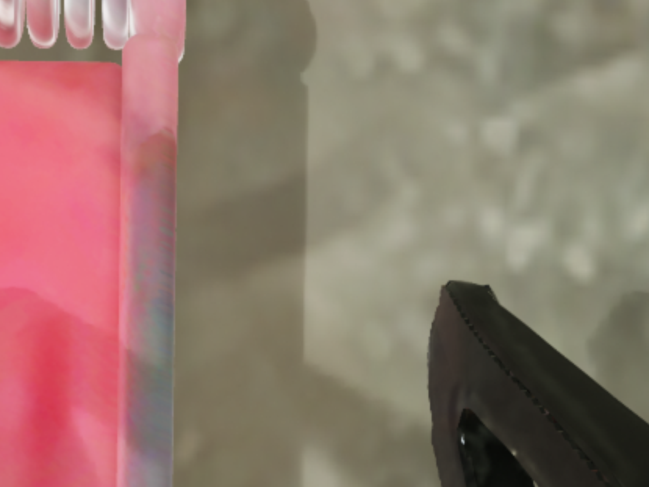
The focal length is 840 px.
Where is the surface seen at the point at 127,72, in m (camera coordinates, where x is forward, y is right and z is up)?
(0.113, -0.027, 0.024)

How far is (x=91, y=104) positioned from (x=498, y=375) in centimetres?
6.3

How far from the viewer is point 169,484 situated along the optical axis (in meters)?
0.120

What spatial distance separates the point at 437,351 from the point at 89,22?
6.5 cm

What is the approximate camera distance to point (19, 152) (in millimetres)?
112

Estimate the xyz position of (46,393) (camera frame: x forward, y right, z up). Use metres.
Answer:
(0.116, -0.039, -0.021)

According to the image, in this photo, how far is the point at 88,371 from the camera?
0.383 feet

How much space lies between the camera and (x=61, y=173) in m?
0.113

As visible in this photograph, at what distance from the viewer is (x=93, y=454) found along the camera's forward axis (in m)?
0.118

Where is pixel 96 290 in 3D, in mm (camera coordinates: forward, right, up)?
(116, -32, -7)

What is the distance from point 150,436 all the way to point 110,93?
0.048 metres

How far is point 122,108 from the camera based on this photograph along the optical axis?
11.4 centimetres

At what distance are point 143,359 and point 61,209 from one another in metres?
0.024

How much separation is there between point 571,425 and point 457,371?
2.2 cm

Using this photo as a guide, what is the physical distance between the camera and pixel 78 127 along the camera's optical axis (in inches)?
4.45

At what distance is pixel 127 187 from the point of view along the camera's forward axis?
114 mm

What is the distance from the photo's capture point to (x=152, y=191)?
0.114 meters

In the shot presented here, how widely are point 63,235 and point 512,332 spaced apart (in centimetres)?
6.0
